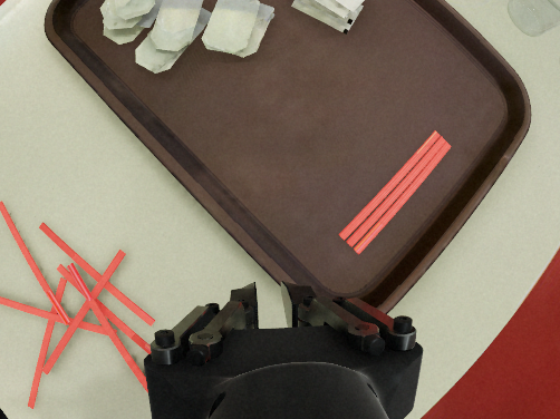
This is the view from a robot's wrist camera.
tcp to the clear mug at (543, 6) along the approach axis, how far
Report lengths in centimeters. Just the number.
5.8
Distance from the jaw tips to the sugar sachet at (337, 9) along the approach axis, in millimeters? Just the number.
82
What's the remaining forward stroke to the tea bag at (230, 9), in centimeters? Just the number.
9.3
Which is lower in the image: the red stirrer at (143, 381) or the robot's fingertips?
the red stirrer at (143, 381)
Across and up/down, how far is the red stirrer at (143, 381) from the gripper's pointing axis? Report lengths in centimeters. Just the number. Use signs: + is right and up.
-9.5, -9.6
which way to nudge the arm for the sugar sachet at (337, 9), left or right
right
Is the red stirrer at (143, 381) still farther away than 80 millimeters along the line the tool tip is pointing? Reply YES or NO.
NO
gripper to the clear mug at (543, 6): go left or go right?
right
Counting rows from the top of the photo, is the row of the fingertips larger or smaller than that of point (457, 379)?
smaller
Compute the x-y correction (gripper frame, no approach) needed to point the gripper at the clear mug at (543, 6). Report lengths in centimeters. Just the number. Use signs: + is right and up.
28.6, 24.7
